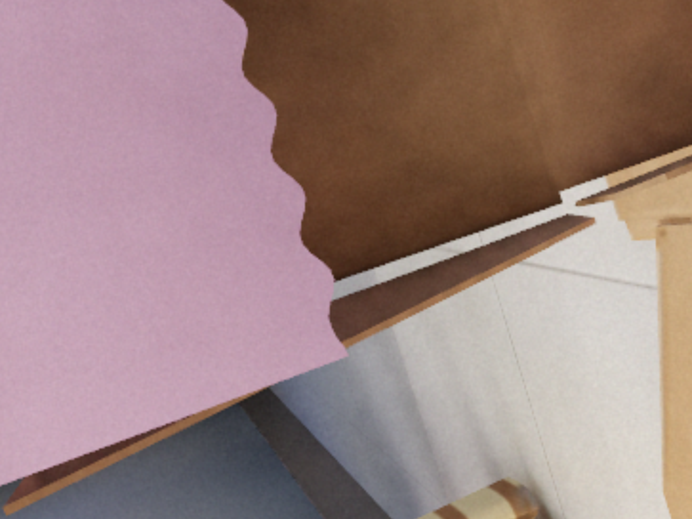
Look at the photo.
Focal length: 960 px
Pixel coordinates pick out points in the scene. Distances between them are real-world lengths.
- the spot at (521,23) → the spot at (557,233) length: 6.8 centimetres
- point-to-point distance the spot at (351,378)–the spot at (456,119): 140.0 centimetres
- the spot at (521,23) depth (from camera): 28.3 centimetres
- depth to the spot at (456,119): 28.5 centimetres
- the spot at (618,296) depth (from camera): 66.6 centimetres
